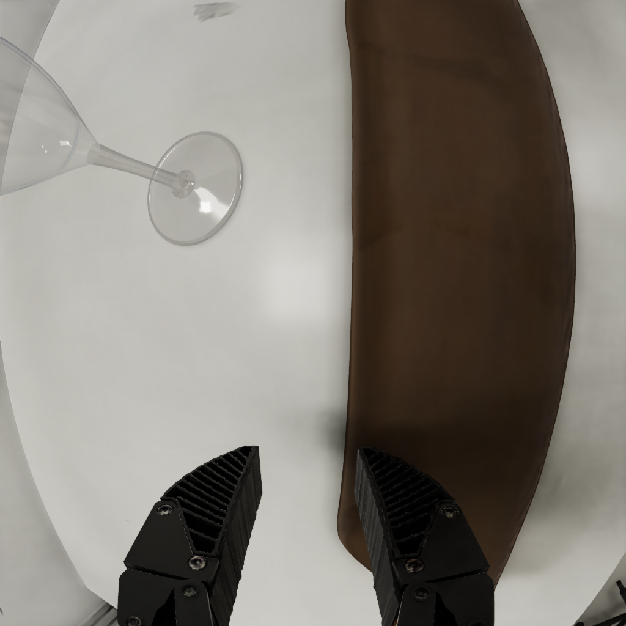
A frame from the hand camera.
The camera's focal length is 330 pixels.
Only counting the approach direction, the point at 44,323 is forward of the fingertip plane by 4.8 inches.
Looking down the gripper's axis, the fingertips are behind the point at 291,180 by 2.2 inches.
To line up with the point at 44,323, the gripper must shift left.
